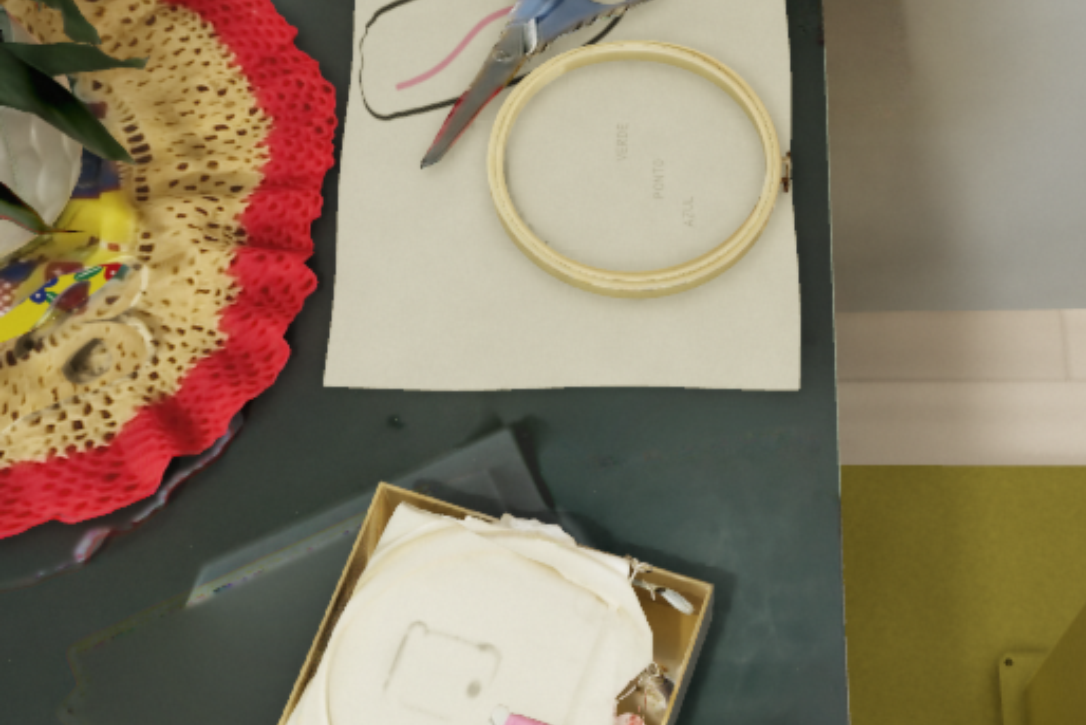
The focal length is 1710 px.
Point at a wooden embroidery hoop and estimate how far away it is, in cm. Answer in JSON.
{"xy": [653, 288], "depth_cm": 87.5}
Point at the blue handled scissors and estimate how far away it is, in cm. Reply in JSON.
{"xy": [569, 13], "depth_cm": 94.0}
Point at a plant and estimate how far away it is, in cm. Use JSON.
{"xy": [34, 94], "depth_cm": 78.3}
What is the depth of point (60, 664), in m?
0.807
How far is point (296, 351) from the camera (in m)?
0.872
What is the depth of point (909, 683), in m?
1.312
